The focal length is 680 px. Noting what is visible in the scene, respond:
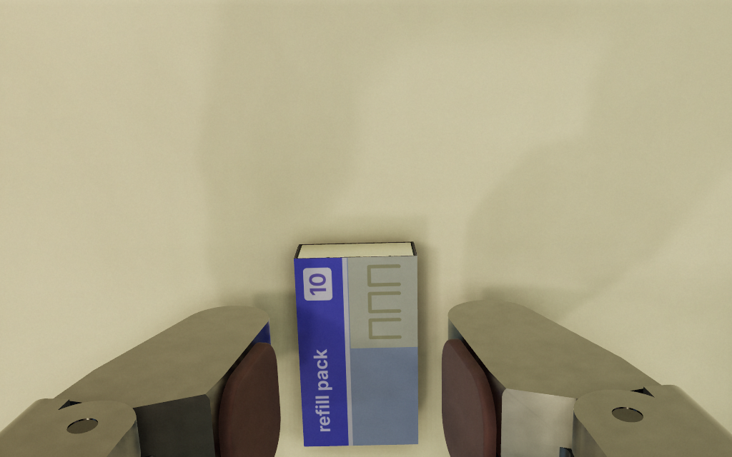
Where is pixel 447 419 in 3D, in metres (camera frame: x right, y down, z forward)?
(0.019, 0.045, 0.159)

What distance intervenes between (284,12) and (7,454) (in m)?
0.117

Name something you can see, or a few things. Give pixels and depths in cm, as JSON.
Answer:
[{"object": "blue staple box", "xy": [377, 370], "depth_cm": 18.3}]

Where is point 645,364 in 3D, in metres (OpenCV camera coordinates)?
(0.081, 0.040, 0.198)

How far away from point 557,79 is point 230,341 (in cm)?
10.6

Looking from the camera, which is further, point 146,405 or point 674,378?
point 674,378

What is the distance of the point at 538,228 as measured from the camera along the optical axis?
187 millimetres

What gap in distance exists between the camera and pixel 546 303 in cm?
19.3

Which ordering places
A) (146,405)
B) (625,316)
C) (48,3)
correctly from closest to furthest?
(146,405)
(48,3)
(625,316)

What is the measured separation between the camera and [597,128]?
0.180 meters

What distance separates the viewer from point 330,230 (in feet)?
0.616

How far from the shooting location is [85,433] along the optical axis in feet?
0.373

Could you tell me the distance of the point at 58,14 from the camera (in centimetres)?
17.3

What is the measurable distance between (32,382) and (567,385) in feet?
0.507

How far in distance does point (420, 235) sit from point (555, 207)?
3.7 cm

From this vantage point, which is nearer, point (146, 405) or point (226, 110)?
point (146, 405)

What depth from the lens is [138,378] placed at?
0.135 metres

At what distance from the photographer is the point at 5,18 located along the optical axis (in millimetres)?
174
